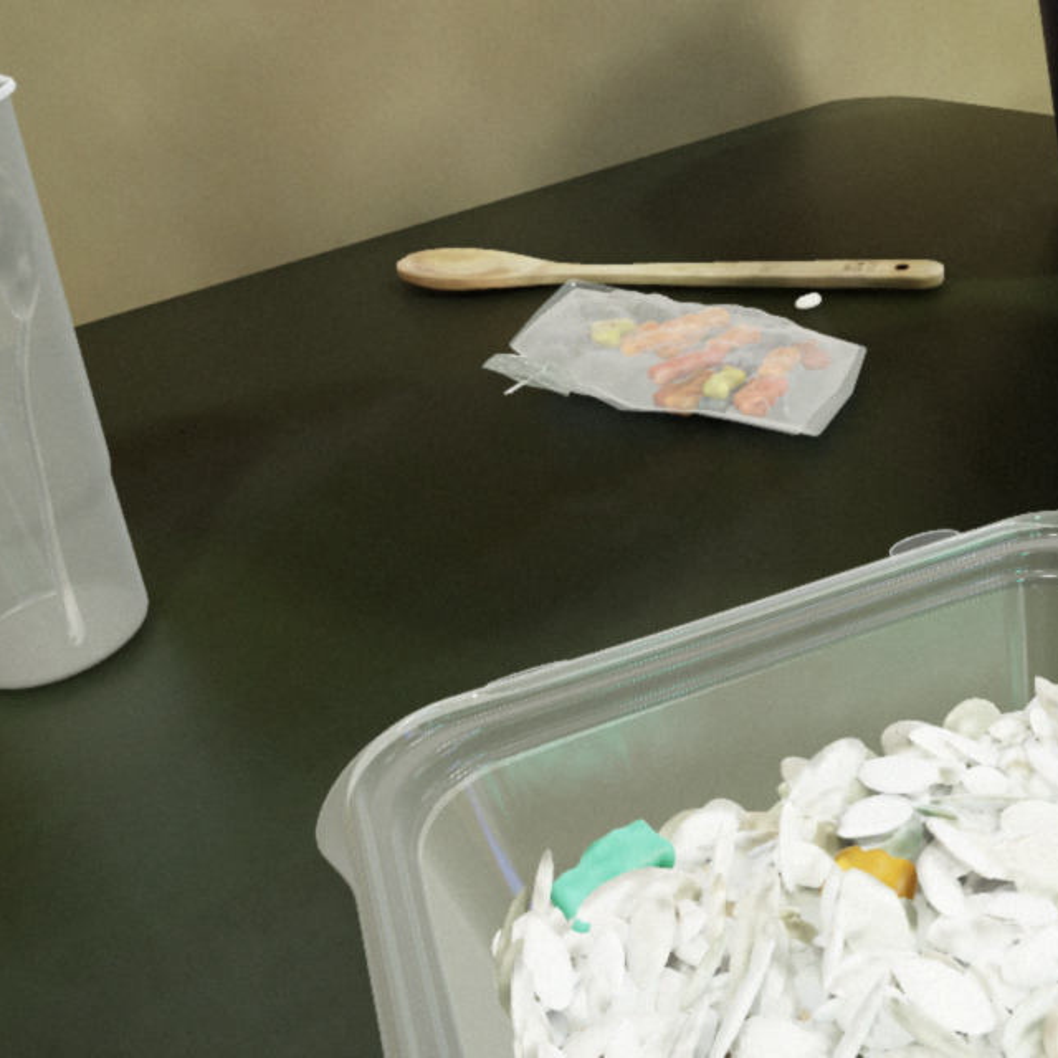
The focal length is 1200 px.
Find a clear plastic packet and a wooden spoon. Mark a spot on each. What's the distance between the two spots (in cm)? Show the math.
Clear plastic packet: pixel (605, 351), depth ≈ 51.1 cm
Wooden spoon: pixel (896, 271), depth ≈ 58.3 cm
Offset in the image plane ≈ 14.6 cm
Depth offset = 58.3 - 51.1 = 7.2 cm
Distance = √(offset in the image plane² + depth offset²) = √(14.6² + 7.2²) = 16.3 cm
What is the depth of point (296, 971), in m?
0.276
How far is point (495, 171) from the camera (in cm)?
80.9
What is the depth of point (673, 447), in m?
0.476
